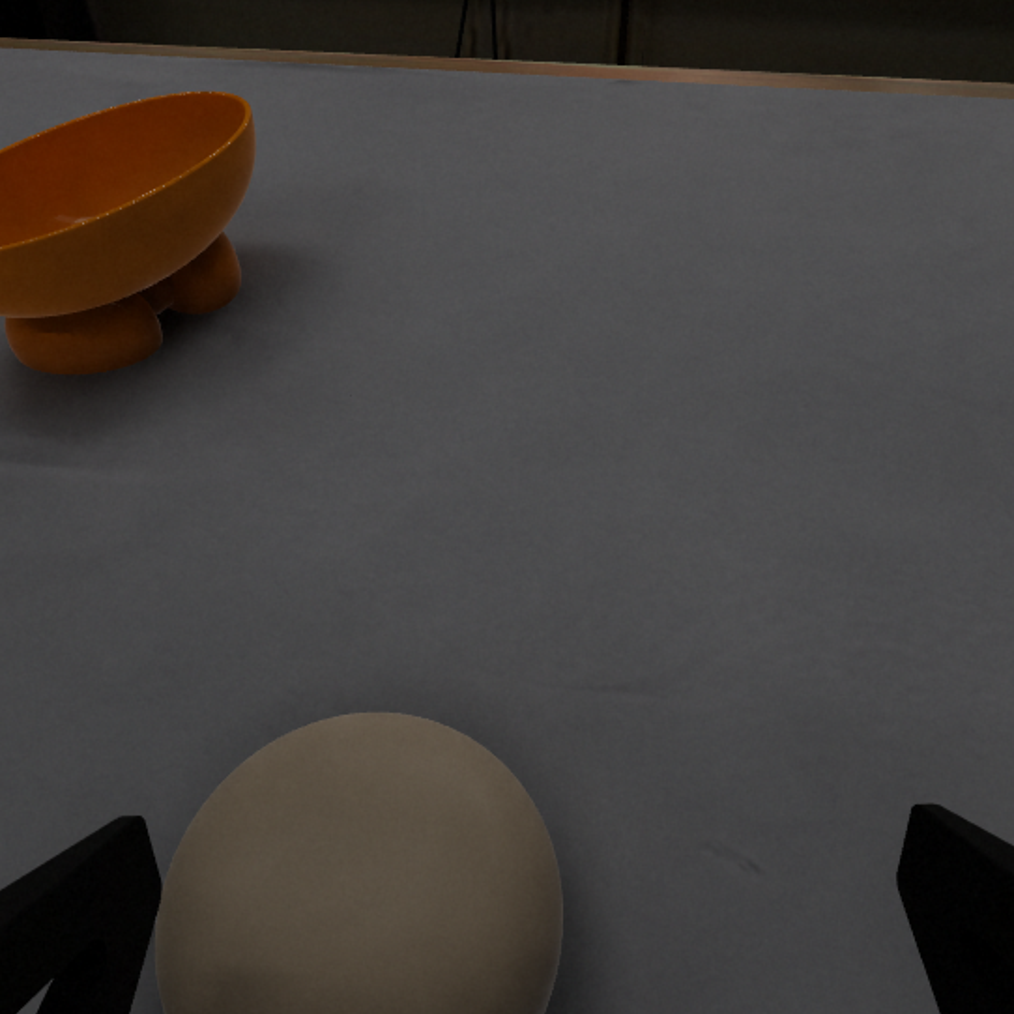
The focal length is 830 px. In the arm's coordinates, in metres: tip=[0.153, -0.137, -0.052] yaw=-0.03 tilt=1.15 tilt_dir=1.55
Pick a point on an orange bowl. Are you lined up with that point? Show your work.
Orange bowl: pixel (88, 304)
Spot straight below the gripper: (525, 913)
Error right in the picture ≈ -0.135 m
Error up in the picture ≈ 0.187 m
Picture right, in the arm's axes = (cos(yaw), sin(yaw)) = (cos(-0.03), sin(-0.03)) = (1.000, -0.030)
Picture up, in the arm's axes = (-sin(yaw), cos(yaw)) = (0.030, 1.000)
Move = error right × picture right + error up × picture up = -0.135 × (1.000, -0.030) + 0.187 × (0.030, 1.000) = (-0.129, 0.191) m
Target = tip + move = (0.153, -0.137) + (-0.129, 0.191) = (0.024, 0.054) m
Distance to move = √((-0.129)² + 0.191²) = 0.230 m
Lined up (within 0.02 m)? 0.230 ≥ 0.02, so no
